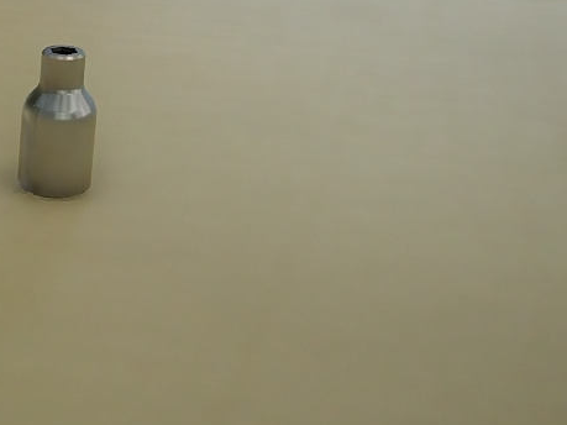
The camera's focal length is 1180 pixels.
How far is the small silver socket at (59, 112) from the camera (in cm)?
18.4
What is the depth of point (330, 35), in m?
0.292
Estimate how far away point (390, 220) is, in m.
0.189
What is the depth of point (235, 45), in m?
0.278
